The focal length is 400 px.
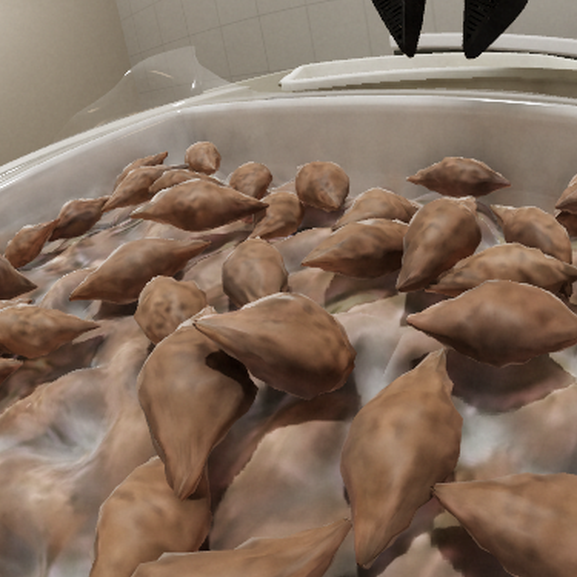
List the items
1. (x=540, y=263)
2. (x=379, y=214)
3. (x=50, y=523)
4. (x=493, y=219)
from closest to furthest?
(x=50, y=523)
(x=540, y=263)
(x=379, y=214)
(x=493, y=219)

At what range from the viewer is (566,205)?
123 millimetres

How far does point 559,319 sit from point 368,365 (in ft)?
0.175

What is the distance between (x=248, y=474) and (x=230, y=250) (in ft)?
0.346

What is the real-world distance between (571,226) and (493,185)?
0.039 m

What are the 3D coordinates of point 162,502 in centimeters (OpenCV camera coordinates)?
(-2.3, 4.1, 6.6)

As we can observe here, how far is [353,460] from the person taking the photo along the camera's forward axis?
0.069 meters

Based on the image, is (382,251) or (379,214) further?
(379,214)

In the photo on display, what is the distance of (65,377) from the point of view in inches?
4.59

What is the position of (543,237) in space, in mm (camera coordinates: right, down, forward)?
(79, -14, 107)

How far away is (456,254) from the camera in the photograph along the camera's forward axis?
11.5 cm

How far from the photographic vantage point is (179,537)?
2.52 inches

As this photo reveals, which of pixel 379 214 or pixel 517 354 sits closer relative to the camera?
pixel 517 354

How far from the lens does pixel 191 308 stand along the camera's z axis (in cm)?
11.8

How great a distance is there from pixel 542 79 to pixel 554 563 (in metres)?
0.392

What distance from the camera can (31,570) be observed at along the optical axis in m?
0.071

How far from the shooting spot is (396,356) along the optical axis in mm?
115

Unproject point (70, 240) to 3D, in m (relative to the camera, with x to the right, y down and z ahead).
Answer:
(-0.132, -0.027, 0.219)

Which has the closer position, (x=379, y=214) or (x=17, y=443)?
(x=17, y=443)

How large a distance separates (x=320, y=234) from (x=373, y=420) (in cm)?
10.5

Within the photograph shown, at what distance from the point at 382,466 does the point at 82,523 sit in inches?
2.79

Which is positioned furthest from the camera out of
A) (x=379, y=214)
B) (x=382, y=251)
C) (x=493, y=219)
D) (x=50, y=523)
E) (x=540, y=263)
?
(x=493, y=219)

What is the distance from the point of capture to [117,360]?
12.3 cm
